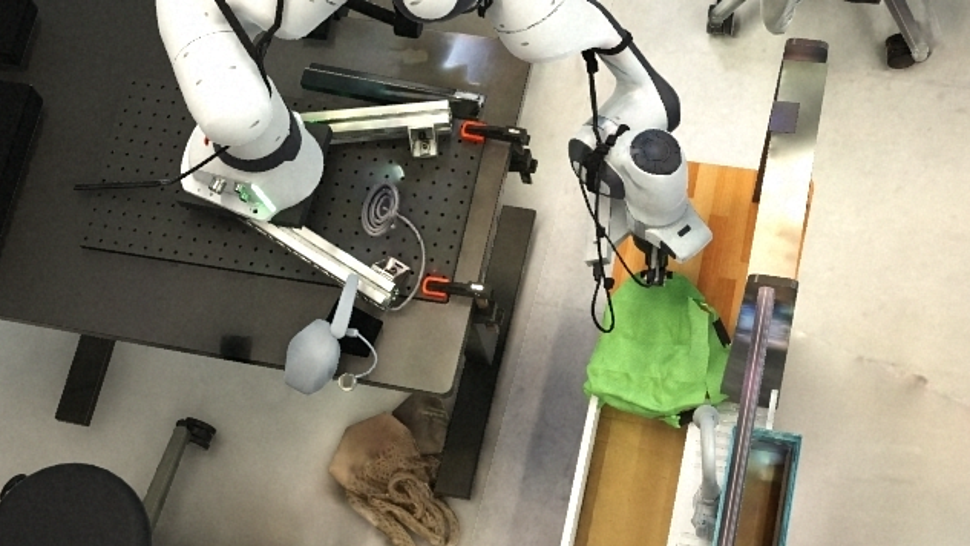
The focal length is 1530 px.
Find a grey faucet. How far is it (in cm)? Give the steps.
Position in the image: (707, 427)
Edge pixels: (706, 404), (706, 499)
Apparent size = 499 − 404 = 95 px
Physical size ≈ 14.1 cm
Depth = focal length × physical size / apparent size = 1530 × 14.1 / 95 = 227.1 cm
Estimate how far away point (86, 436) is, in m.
3.106
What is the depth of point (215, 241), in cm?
240.1
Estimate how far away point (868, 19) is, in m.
3.174
